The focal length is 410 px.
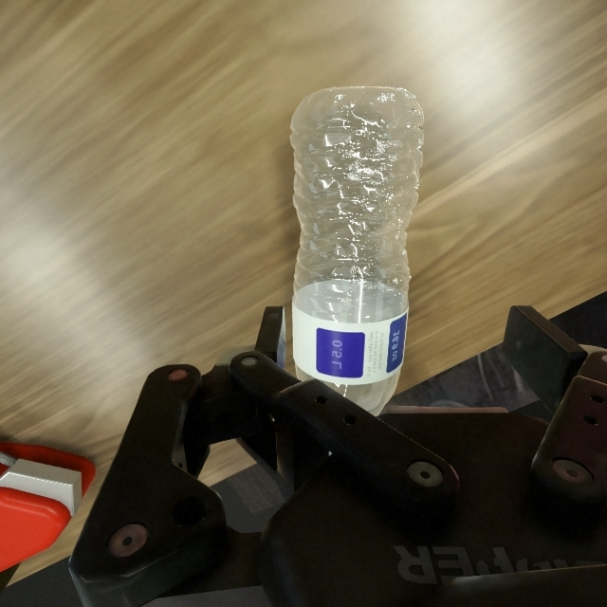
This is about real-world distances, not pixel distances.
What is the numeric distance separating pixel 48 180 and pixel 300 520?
0.787 feet

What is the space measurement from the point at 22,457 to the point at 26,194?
181 mm

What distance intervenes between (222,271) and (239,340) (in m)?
0.049

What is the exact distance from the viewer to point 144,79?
8.31 inches

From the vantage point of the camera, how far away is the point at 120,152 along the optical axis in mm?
225

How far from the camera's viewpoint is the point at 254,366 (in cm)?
11.0

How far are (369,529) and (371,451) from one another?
13 mm

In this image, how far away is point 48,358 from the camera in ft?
0.900

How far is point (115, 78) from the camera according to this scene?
0.211 metres

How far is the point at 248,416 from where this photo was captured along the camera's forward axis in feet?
0.370

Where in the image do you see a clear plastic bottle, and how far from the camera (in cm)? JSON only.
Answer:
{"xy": [343, 286], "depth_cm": 19.1}

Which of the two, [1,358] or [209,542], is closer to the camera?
[209,542]

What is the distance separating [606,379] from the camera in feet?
0.338

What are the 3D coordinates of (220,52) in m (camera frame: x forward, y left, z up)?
(0.207, 0.042, 0.127)

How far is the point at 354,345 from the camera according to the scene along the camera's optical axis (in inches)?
7.92

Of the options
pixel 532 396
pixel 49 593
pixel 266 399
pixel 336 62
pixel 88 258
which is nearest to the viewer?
pixel 266 399

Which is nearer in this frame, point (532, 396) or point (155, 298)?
point (155, 298)

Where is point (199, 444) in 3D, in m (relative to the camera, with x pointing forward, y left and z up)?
(0.111, 0.028, -0.038)
